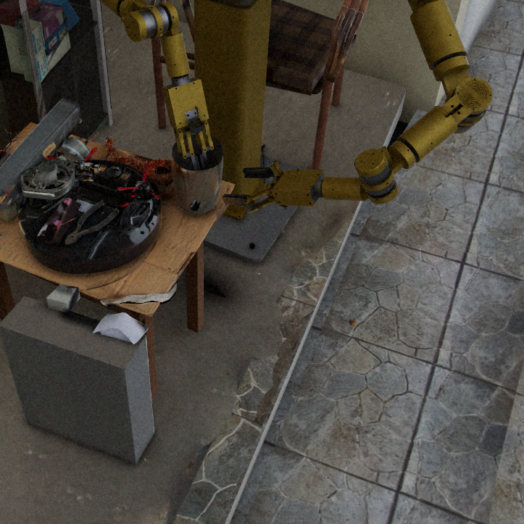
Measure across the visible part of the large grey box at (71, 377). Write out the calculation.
True size ≈ 35.9 cm
Edge pixels: (6, 356), (152, 403)
Size in pixels = sqrt((152 - 6)^2 + (403 - 356)^2) = 153 px
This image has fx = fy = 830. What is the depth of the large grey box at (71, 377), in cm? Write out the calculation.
Distance from the camera = focal length * true size / size in pixels = 830 * 35.9 / 153 = 194.8 cm
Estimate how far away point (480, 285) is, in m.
2.52
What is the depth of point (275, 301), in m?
2.39
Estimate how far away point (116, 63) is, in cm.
322.3
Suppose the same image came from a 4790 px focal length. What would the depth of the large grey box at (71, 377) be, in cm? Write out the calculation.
Distance from the camera = focal length * true size / size in pixels = 4790 * 35.9 / 153 = 1123.9 cm
